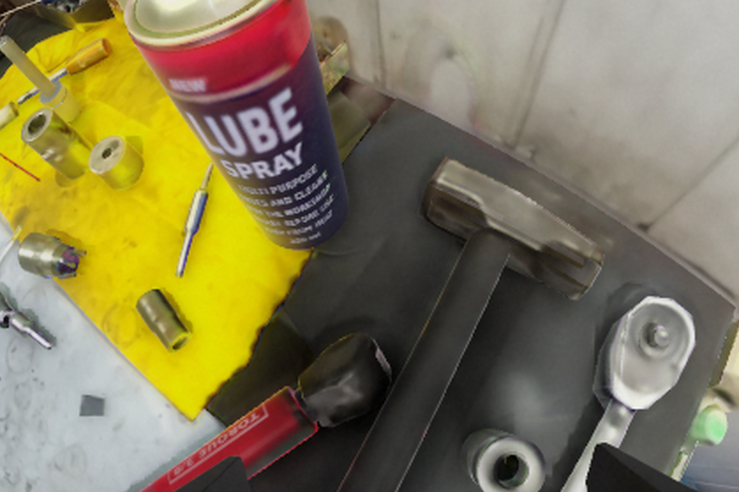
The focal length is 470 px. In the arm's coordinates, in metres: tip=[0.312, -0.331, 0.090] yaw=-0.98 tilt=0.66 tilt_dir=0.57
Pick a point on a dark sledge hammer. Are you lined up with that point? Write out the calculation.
Dark sledge hammer: pixel (508, 217)
Spot straight below the gripper: (410, 449)
Offset right in the picture: about 0.052 m
Offset up in the picture: about 0.111 m
Picture right, in the arm's axes = (cos(yaw), sin(yaw)) = (cos(-0.98), sin(-0.98)) = (0.557, -0.830)
Picture up, in the arm's axes = (-sin(yaw), cos(yaw)) = (0.830, 0.557)
Move = offset right * picture right + offset up * picture up = 0.052 * (0.557, -0.830) + 0.111 * (0.830, 0.557) = (0.121, 0.019) m
New position = tip + move = (0.312, -0.331) + (0.121, 0.019) = (0.433, -0.312) m
Distance to move = sqrt(0.121^2 + 0.019^2) = 0.122 m
Lined up (within 0.02 m)? 0.122 >= 0.02, so no
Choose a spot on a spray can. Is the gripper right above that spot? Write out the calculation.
Spray can: pixel (216, 14)
Spot straight below the gripper: (410, 449)
Offset right in the picture: about -0.053 m
Offset up in the picture: about 0.117 m
Picture right, in the arm's axes = (cos(yaw), sin(yaw)) = (cos(-0.98), sin(-0.98)) = (0.557, -0.830)
Picture up, in the arm's axes = (-sin(yaw), cos(yaw)) = (0.830, 0.557)
Move = offset right * picture right + offset up * picture up = -0.053 * (0.557, -0.830) + 0.117 * (0.830, 0.557) = (0.068, 0.109) m
New position = tip + move = (0.312, -0.331) + (0.068, 0.109) = (0.380, -0.222) m
Distance to move = sqrt(0.068^2 + 0.109^2) = 0.128 m
Lined up (within 0.02 m)? 0.128 >= 0.02, so no
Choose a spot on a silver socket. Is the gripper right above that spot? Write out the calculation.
Silver socket: pixel (522, 464)
Spot straight below the gripper: (410, 449)
Offset right in the picture: about 0.051 m
Offset up in the picture: about -0.009 m
Picture right, in the arm's axes = (cos(yaw), sin(yaw)) = (cos(-0.98), sin(-0.98)) = (0.557, -0.830)
Picture up, in the arm's axes = (-sin(yaw), cos(yaw)) = (0.830, 0.557)
Move = offset right * picture right + offset up * picture up = 0.051 * (0.557, -0.830) + (-0.009) * (0.830, 0.557) = (0.021, -0.047) m
New position = tip + move = (0.312, -0.331) + (0.021, -0.047) = (0.333, -0.378) m
Distance to move = sqrt(0.021^2 + (-0.047)^2) = 0.051 m
Lined up (within 0.02 m)? 0.051 >= 0.02, so no
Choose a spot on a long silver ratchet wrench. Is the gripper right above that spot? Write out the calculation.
Long silver ratchet wrench: pixel (653, 334)
Spot straight below the gripper: (410, 449)
Offset right in the picture: about 0.129 m
Offset up in the picture: about 0.052 m
Picture right, in the arm's axes = (cos(yaw), sin(yaw)) = (cos(-0.98), sin(-0.98)) = (0.557, -0.830)
Picture up, in the arm's axes = (-sin(yaw), cos(yaw)) = (0.830, 0.557)
Move = offset right * picture right + offset up * picture up = 0.129 * (0.557, -0.830) + 0.052 * (0.830, 0.557) = (0.115, -0.078) m
New position = tip + move = (0.312, -0.331) + (0.115, -0.078) = (0.427, -0.409) m
Distance to move = sqrt(0.115^2 + (-0.078)^2) = 0.139 m
Lined up (within 0.02 m)? 0.139 >= 0.02, so no
